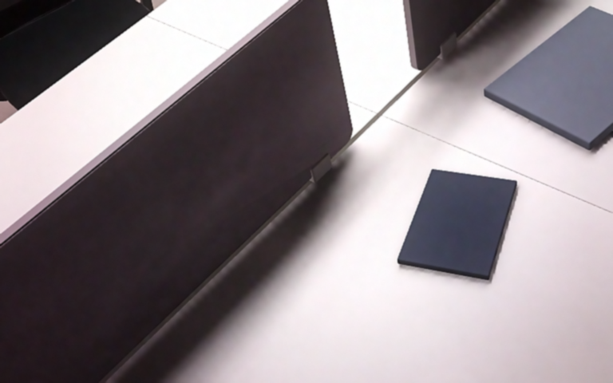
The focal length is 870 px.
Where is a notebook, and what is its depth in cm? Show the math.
Pixel: (435, 238)
Edge pixels: (416, 210), (501, 235)
Size in the image = sqrt((501 - 416)**2 + (235 - 210)**2) = 89 px
Physical size ~ 15.2 cm
Depth = focal length * physical size / size in the image = 870 * 15.2 / 89 = 148.6 cm
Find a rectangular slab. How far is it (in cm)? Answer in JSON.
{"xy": [566, 65], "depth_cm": 164.4}
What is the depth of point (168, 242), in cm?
134.5
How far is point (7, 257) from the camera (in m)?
1.120
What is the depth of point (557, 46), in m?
1.685
